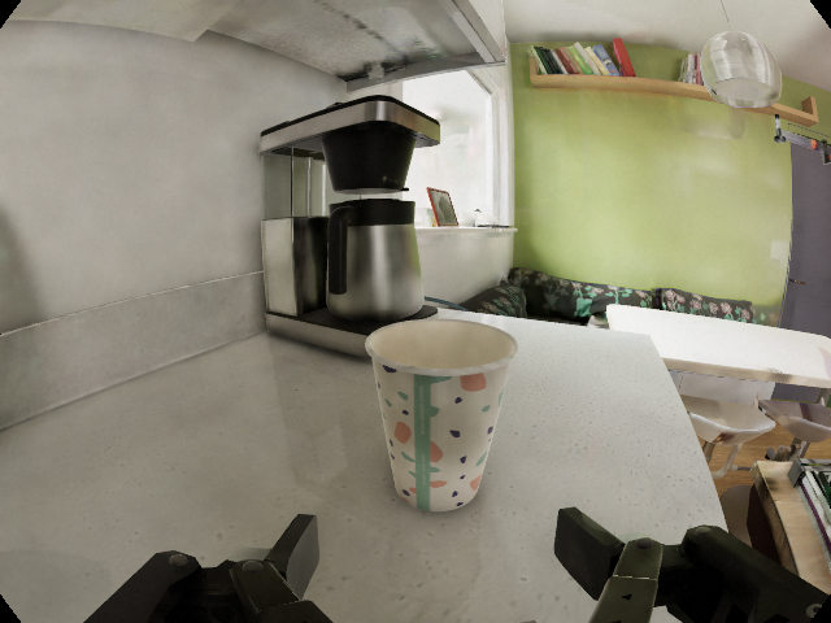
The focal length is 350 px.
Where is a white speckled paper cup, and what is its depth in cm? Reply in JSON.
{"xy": [436, 447], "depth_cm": 17.8}
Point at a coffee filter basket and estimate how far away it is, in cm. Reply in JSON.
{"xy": [351, 162], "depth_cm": 42.9}
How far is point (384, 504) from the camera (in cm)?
20.6
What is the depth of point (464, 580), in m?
0.145
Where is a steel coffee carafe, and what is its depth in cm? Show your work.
Pixel: (374, 251)
Endpoints: (375, 201), (375, 321)
Size in pixels = 321 - 201 = 120 px
Physical size: about 16.5 cm
Depth = focal length * physical size / size in pixels = 350 * 16.5 / 120 = 48.1 cm
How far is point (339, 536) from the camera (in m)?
0.176
